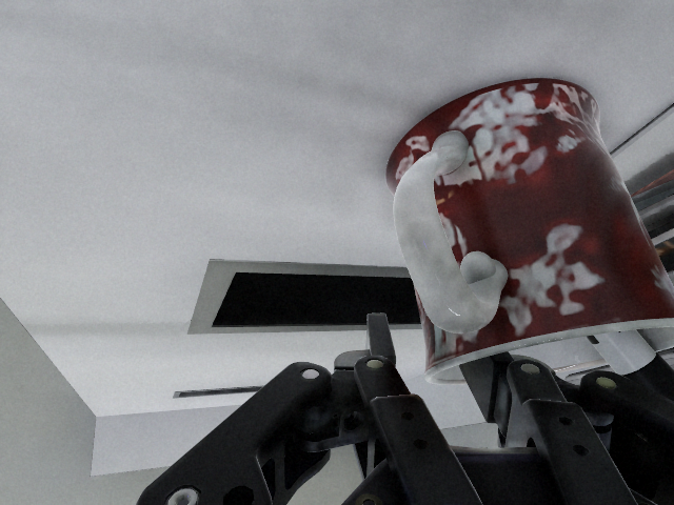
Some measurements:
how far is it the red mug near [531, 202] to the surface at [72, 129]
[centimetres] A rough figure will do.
16 cm.
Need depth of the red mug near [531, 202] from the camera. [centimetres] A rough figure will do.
14 cm.
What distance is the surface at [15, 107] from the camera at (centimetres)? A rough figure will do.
14 cm.
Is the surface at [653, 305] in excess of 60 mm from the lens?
Yes.
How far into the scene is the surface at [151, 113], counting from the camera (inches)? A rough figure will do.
6 in.
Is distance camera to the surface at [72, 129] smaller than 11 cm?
No.
